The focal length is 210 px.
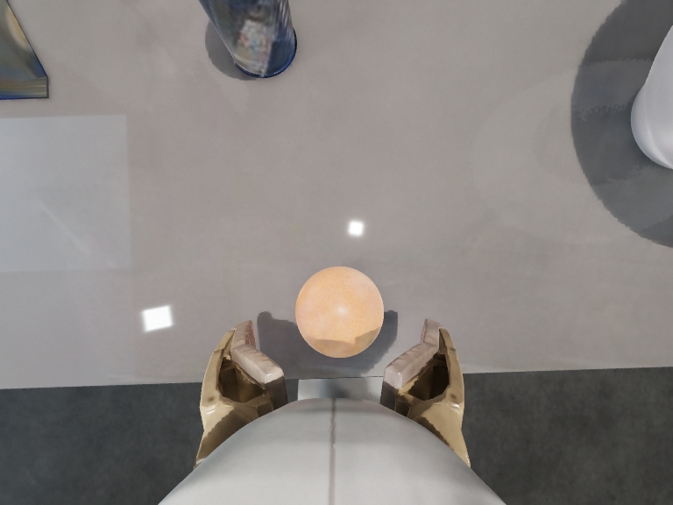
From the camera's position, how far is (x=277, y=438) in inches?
2.13

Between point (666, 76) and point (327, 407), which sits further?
point (666, 76)

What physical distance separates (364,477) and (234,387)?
3.95 inches

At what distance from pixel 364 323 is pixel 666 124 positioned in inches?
13.61

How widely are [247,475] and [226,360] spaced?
8.6 centimetres

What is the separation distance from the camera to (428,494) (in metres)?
0.043

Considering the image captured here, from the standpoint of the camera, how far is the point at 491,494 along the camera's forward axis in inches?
1.88

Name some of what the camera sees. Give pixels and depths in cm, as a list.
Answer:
- orange (347, 295): 17.6 cm

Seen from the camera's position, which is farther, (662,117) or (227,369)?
(662,117)

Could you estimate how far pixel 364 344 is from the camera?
183mm

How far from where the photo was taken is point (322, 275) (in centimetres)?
19.4

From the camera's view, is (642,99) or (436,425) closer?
(436,425)

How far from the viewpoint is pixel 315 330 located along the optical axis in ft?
0.574

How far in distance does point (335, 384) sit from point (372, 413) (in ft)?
2.362

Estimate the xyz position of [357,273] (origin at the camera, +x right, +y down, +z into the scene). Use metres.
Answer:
(0.020, 0.019, 0.200)

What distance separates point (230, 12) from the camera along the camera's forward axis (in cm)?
18.8

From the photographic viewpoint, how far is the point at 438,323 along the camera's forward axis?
0.155 m

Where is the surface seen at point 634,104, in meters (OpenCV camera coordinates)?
(0.358, -0.177, 0.256)
